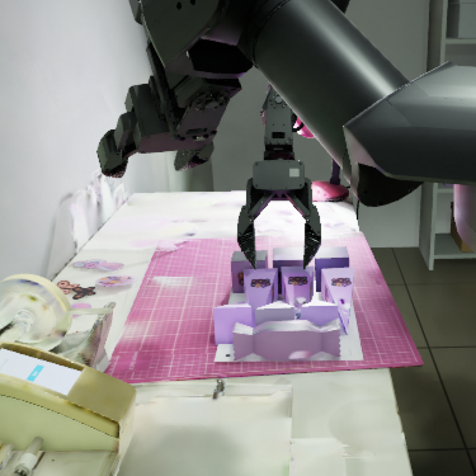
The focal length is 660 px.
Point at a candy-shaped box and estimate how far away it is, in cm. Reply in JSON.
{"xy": [276, 333], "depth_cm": 93.2}
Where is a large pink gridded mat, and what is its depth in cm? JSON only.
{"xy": [177, 268], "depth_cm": 129.3}
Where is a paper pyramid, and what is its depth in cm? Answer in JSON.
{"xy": [343, 287], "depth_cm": 109.4}
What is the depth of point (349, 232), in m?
1.483
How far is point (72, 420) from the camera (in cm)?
70.0
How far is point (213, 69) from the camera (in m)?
0.539
